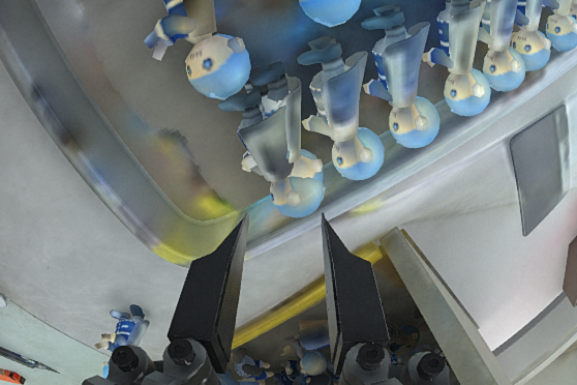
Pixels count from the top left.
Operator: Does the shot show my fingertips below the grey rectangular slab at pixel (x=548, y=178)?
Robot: yes
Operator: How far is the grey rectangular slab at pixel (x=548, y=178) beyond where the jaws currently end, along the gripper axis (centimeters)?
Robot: 8.8 centimeters
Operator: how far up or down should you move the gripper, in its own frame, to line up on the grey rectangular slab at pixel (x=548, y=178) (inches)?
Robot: down 1.7 inches
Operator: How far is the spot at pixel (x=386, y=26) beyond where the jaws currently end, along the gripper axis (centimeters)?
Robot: 1.7 centimeters
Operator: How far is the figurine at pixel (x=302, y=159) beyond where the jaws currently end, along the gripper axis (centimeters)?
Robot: 2.2 centimeters
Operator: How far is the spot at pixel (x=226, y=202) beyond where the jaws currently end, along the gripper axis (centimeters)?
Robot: 3.4 centimeters
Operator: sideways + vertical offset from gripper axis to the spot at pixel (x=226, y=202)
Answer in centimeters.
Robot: left 3.1 centimeters, then down 1.8 centimeters
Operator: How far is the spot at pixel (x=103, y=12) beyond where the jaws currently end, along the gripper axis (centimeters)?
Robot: 2.3 centimeters
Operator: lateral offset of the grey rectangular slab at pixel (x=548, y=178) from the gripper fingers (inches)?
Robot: right 9.2 inches
